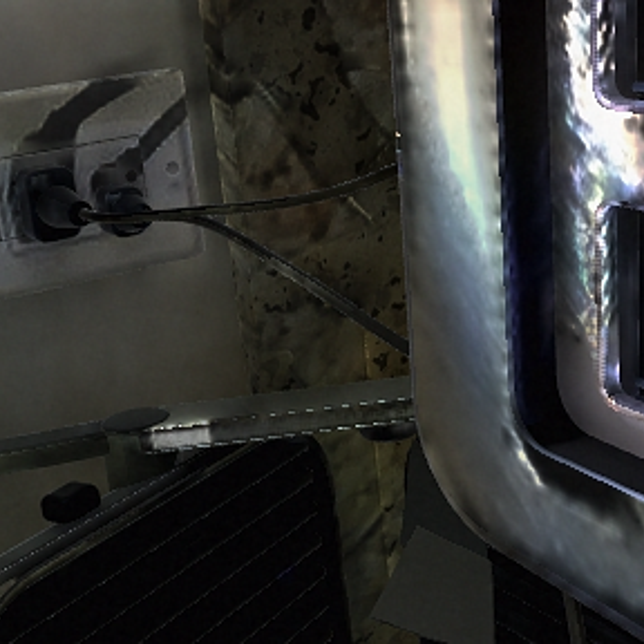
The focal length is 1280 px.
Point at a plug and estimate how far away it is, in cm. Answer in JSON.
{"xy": [43, 218], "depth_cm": 51.2}
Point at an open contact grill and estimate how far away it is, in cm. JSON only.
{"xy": [211, 551], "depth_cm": 51.1}
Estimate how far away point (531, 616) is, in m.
0.480
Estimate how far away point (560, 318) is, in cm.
26.5
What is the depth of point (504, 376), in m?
0.265
